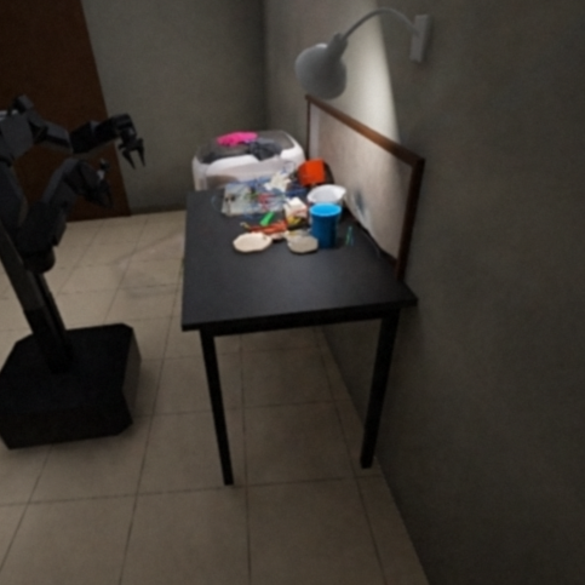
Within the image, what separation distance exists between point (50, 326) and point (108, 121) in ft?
2.924

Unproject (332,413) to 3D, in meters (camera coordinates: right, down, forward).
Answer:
(0.154, 0.597, 1.942)

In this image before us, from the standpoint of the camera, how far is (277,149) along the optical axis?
88.64 inches

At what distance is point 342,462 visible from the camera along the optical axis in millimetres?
1706

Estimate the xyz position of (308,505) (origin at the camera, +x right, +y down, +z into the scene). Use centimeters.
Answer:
(3.7, 83.3, 152.4)

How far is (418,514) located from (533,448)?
680 mm

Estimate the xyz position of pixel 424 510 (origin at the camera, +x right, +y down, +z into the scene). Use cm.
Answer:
(39.4, 70.7, 130.8)

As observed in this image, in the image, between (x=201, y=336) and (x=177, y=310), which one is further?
(x=177, y=310)

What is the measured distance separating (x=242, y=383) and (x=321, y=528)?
846 mm

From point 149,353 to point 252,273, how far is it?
4.021 feet

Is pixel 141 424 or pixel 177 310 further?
pixel 177 310

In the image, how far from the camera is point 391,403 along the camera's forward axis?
1.517 m

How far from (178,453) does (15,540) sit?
680 mm

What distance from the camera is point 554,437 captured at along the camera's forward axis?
0.781 m

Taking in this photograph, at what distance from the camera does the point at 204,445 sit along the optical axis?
1.752m

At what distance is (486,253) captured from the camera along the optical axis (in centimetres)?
95.2

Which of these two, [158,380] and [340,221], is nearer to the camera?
[340,221]

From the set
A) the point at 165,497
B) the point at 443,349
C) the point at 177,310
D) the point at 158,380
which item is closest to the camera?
the point at 443,349

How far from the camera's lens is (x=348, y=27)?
1691mm

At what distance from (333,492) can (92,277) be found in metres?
2.458

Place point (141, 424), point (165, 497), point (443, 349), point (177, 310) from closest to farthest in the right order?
point (443, 349) < point (165, 497) < point (141, 424) < point (177, 310)

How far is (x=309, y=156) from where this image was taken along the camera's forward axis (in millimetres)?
2460

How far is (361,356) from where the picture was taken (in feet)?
5.964
